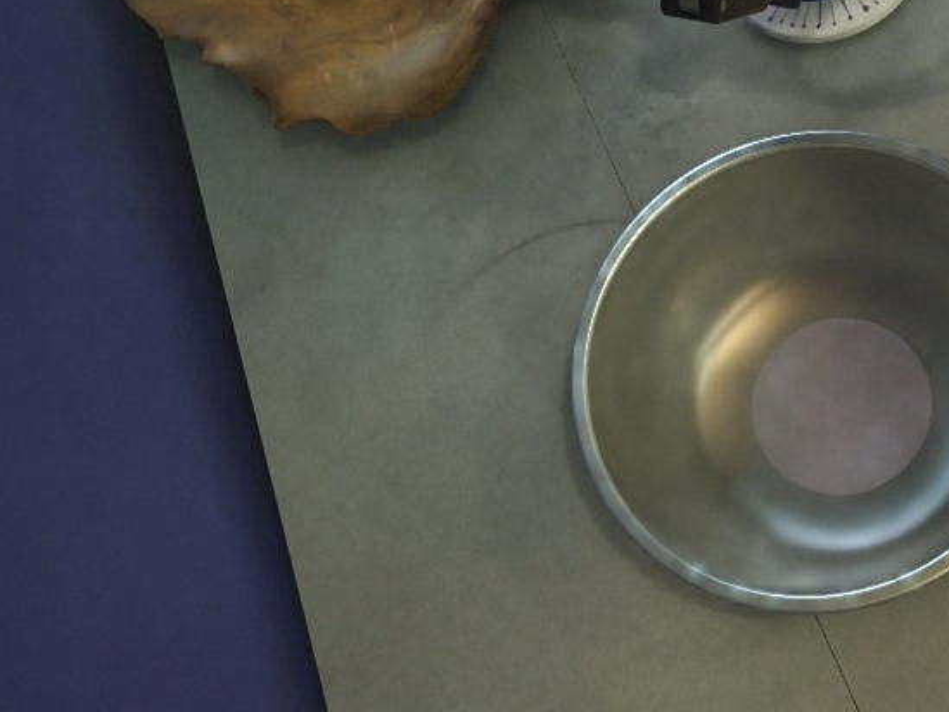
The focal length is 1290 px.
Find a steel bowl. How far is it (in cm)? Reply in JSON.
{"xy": [721, 365], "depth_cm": 59.1}
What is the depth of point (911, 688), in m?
0.519
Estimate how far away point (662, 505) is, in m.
0.535
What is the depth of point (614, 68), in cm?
68.2
